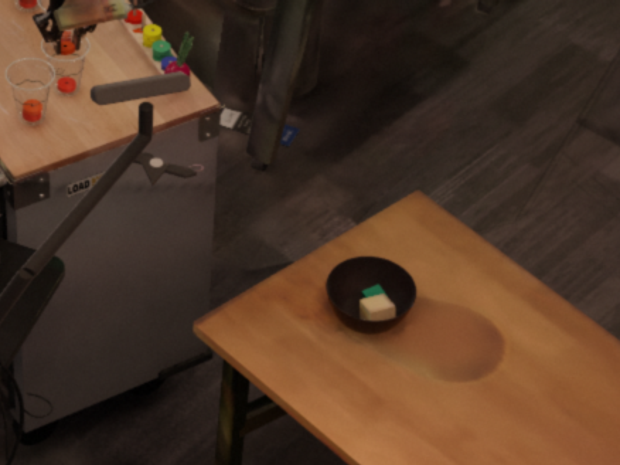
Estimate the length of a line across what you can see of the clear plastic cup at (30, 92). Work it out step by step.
True size ≈ 12.9 cm
Opposite edges: (30, 58), (30, 126)
Apparent size = 126 - 58 = 68 px
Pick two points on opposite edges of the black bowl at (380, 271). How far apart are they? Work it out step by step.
True size ≈ 16.8 cm
Opposite edges: (326, 295), (416, 295)
Apparent size = 416 - 326 = 90 px
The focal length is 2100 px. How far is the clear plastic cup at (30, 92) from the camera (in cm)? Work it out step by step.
Depth = focal length * true size / apparent size = 2100 * 12.9 / 68 = 398.4 cm
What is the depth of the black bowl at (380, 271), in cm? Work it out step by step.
Depth = focal length * true size / apparent size = 2100 * 16.8 / 90 = 392.0 cm
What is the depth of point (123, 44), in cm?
422.9
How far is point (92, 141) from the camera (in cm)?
402.5
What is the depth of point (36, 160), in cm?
397.3
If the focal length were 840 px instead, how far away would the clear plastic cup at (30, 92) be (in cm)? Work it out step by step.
Depth = focal length * true size / apparent size = 840 * 12.9 / 68 = 159.4 cm
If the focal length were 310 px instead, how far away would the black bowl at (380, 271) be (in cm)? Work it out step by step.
Depth = focal length * true size / apparent size = 310 * 16.8 / 90 = 57.9 cm
